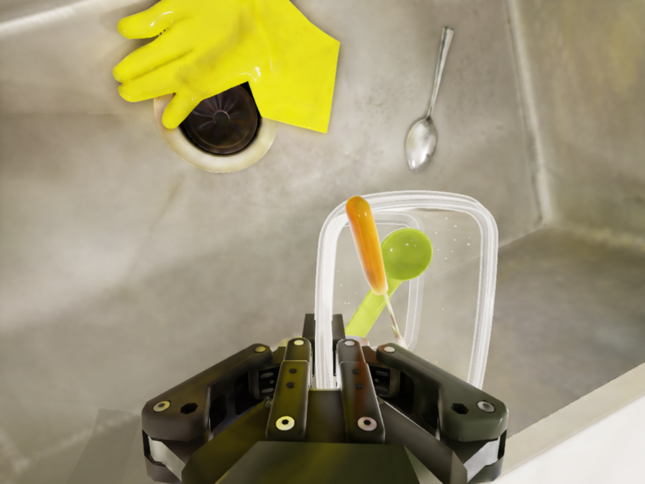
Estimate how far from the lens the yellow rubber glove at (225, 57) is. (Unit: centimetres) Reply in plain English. It's about 32.1 cm away.
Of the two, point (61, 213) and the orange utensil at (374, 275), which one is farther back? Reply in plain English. It would be point (61, 213).
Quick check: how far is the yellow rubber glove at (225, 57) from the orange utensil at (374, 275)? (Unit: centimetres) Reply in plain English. Around 26.9 cm, point to point.
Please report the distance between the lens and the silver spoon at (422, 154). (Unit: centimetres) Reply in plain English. Around 38.3 cm.
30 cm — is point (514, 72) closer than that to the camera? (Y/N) N
